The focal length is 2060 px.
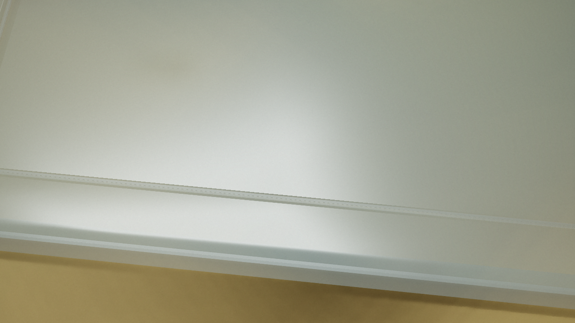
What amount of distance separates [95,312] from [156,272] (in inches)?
0.71

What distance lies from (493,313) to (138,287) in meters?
0.087

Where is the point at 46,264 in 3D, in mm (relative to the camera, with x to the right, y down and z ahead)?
(-60, 26, 512)

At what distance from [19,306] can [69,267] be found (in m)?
0.016

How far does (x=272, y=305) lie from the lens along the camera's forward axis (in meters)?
0.499

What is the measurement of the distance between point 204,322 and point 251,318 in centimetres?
1.1

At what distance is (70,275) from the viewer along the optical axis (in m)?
0.510

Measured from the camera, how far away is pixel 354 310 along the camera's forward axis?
19.55 inches

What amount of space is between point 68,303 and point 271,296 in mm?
50

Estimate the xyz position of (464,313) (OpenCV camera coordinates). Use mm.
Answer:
(42, 36, 493)

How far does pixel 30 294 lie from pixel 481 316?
0.111 meters

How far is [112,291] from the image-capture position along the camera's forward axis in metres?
0.506

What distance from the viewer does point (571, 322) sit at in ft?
1.605

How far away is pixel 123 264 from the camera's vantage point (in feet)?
1.672

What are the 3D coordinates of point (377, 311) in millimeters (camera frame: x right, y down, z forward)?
(22, 36, 496)

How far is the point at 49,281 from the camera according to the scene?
0.509m

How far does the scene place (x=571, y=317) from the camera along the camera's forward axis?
1.608 ft

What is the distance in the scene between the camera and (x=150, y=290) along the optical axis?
1.657 feet
